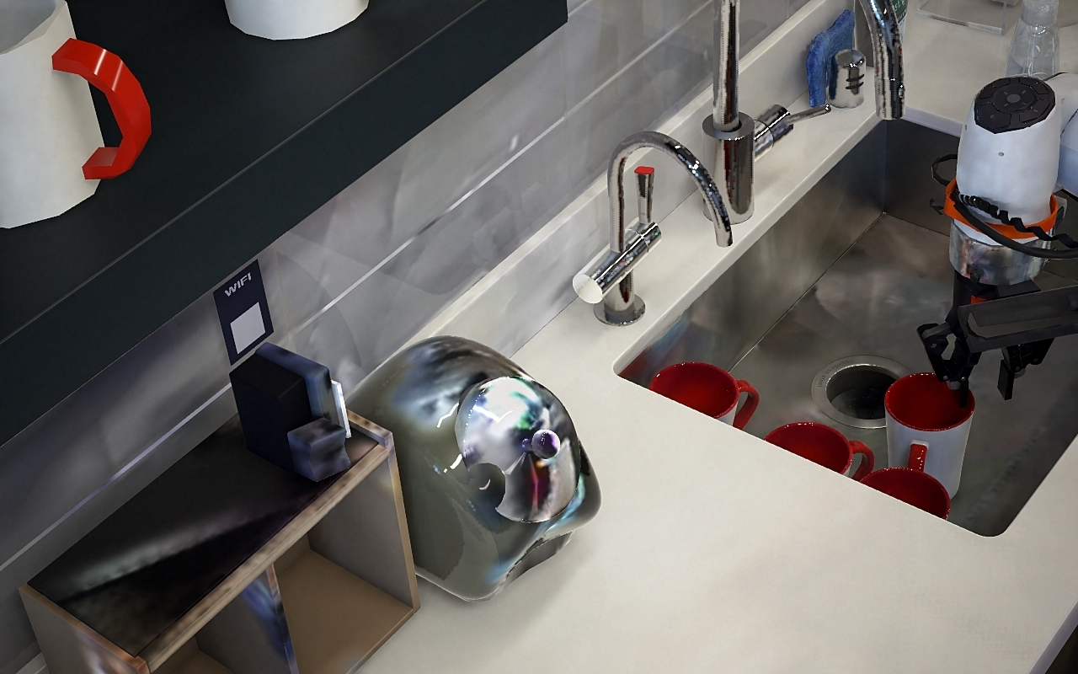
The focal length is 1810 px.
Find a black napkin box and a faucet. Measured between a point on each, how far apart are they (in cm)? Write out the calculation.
Black napkin box: at (277, 430), depth ~ 136.0 cm
Faucet: at (886, 29), depth ~ 160.8 cm
Gap across the image ~ 61.2 cm
Depth gap = 160.8 - 136.0 = 24.8 cm
Distance = sqrt(gap across the image**2 + depth gap**2) = sqrt(61.2**2 + 24.8**2) = 66.0 cm
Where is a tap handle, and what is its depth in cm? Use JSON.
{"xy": [777, 127], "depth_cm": 191.5}
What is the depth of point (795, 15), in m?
2.035
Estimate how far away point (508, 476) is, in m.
1.449
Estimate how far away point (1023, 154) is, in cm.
154.4
